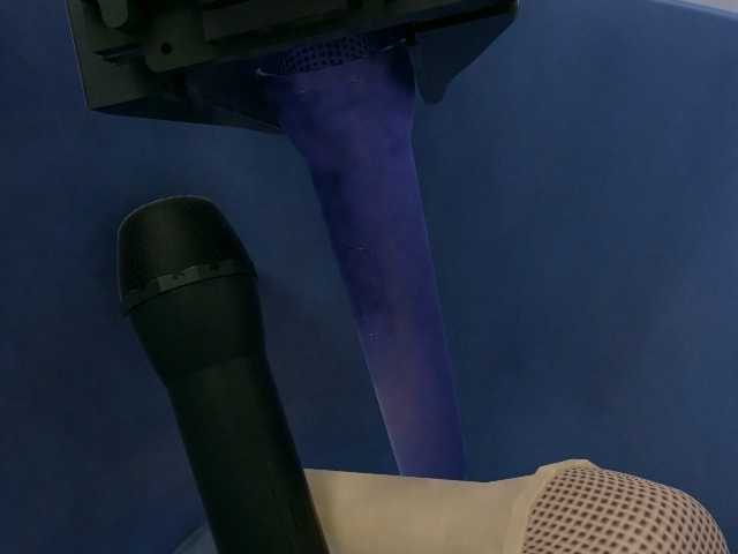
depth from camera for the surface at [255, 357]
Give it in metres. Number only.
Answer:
0.214
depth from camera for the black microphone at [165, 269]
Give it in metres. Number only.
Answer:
0.204
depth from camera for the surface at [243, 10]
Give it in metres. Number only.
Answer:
0.119
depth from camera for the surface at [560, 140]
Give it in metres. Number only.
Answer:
0.223
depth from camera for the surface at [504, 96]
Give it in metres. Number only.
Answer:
0.230
